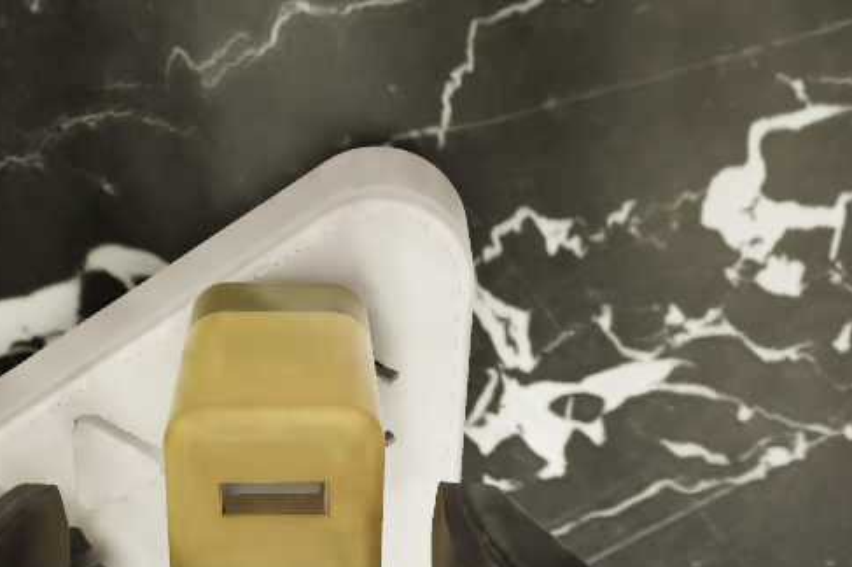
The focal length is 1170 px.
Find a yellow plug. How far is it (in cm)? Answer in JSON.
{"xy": [301, 431], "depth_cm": 13.5}
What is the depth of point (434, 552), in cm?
14.6
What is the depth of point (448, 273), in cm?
17.4
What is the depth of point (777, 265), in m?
0.20
